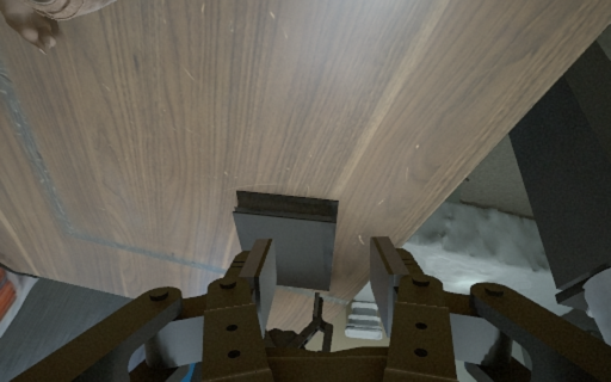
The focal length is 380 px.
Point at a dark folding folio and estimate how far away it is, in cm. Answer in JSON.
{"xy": [306, 266], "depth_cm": 52.2}
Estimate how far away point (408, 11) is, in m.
0.272
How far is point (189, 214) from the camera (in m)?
0.509
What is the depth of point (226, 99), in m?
0.354
